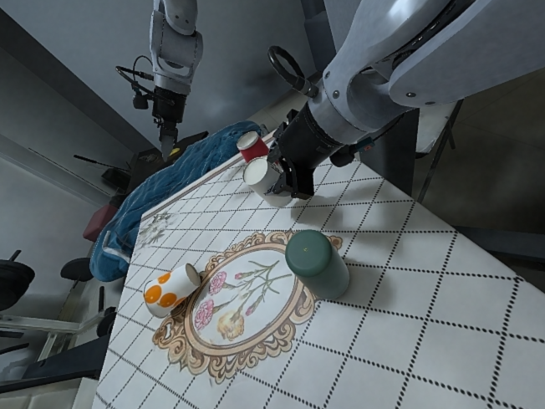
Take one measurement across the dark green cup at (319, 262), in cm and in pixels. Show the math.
Physical span ≈ 6.0 cm
Opposite edges: (299, 280), (335, 249)
Apparent span = √((335 - 299)² + (280 - 249)²) = 48 px
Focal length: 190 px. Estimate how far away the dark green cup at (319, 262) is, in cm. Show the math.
Depth = focal length · physical span / apparent span = 190 · 6.0 / 48 = 23.8 cm
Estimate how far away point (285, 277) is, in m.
0.341
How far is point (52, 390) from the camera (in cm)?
69.9
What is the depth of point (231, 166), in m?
0.656
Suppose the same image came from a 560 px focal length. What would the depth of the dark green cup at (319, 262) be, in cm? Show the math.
Depth = focal length · physical span / apparent span = 560 · 6.0 / 48 = 70.0 cm
